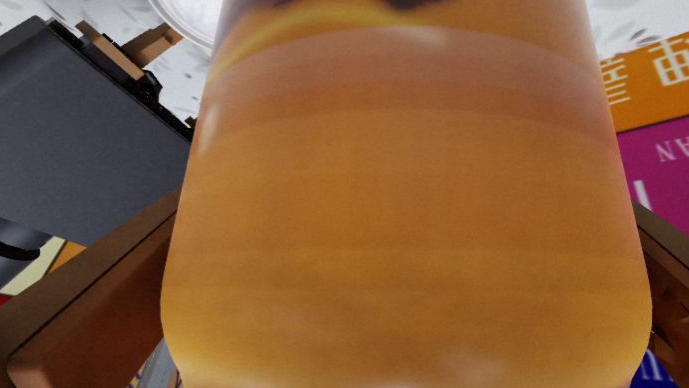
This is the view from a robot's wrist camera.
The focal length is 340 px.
Prompt: Estimate how far from the lens pixel (36, 53) is. Round it.
Response: 18cm.

Prompt: For this image, is the camera closer to pixel (451, 296) or not, when compared with pixel (18, 221)?
Response: Yes.

Prompt: Please tell me the depth of pixel (688, 231) as seen from the camera. Round it.
Response: 23cm.

Prompt: Would you say pixel (640, 213) sits under 7cm away from the camera?
Response: Yes.

